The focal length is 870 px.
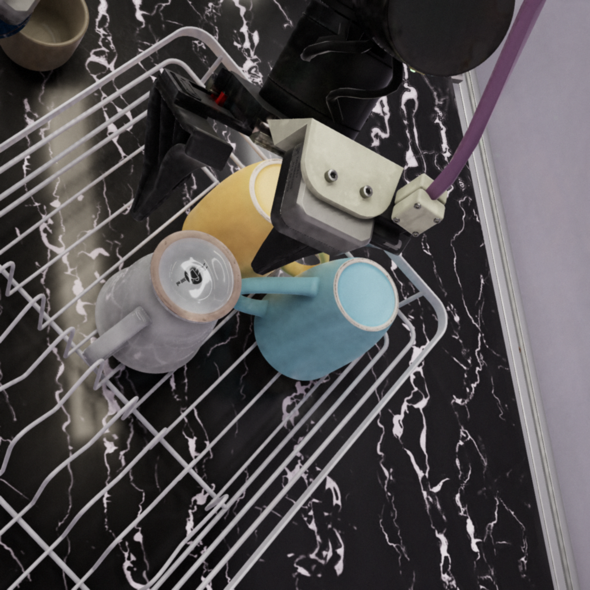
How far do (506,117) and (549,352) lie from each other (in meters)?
0.262

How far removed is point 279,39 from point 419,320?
30.2cm

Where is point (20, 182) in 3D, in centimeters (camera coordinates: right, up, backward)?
(-19.5, 8.0, -62.1)

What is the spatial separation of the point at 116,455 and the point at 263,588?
15.4 cm

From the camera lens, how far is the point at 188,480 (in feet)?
2.199

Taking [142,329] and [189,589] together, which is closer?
[142,329]

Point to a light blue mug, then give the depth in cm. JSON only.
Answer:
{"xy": [355, 309], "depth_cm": 63.1}

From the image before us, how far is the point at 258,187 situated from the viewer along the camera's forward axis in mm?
627

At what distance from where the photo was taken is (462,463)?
2.595 feet

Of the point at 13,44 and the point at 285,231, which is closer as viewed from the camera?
the point at 285,231

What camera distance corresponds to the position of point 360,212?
38.3cm

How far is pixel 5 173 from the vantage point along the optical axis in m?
0.677

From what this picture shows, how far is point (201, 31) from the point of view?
654 mm

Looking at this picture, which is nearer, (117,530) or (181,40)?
(117,530)

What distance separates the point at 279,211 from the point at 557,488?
1.978ft

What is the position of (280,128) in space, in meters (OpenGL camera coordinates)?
(-0.006, 0.077, -0.403)

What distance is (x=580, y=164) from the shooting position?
0.860 metres

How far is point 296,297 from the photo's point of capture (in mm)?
654

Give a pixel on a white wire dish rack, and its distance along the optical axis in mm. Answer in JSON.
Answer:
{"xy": [129, 408], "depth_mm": 603}

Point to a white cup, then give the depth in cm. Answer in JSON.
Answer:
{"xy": [188, 267], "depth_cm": 59.6}
